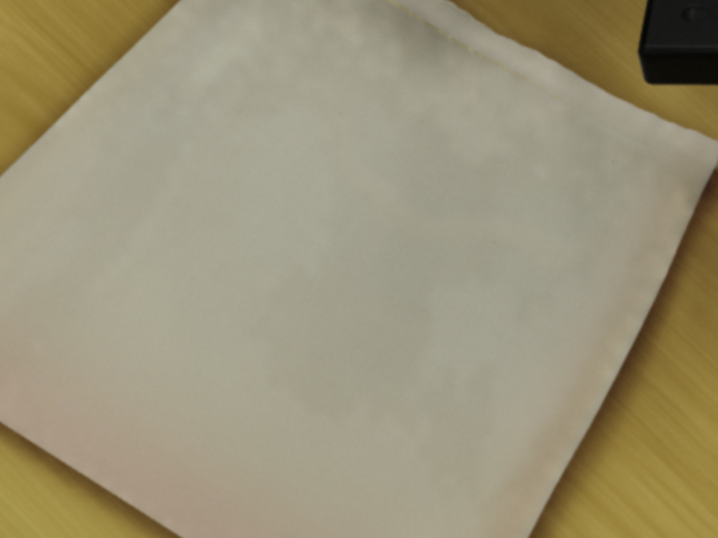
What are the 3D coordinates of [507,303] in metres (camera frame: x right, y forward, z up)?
(0.063, 0.868, -0.014)

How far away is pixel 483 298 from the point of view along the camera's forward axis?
0.867 m

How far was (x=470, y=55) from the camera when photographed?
3.079 ft

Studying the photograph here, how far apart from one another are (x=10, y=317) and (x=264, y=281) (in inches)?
4.13

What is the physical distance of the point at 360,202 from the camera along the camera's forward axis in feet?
2.883

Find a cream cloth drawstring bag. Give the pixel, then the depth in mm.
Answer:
(388, 186), 886 mm

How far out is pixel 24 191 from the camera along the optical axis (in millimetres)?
853

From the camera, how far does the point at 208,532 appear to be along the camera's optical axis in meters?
0.791

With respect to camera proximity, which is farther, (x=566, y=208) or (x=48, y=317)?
(x=566, y=208)

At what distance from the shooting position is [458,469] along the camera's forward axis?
2.709ft

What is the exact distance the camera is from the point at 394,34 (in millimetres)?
933

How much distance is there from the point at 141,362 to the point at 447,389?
0.410 ft

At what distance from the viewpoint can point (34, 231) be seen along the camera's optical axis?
0.843m

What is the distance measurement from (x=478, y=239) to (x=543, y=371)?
0.067 m

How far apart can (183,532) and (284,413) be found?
0.218 ft

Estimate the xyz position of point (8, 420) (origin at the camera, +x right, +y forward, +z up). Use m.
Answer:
(-0.136, 0.799, -0.059)

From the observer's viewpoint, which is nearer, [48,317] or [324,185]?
[48,317]
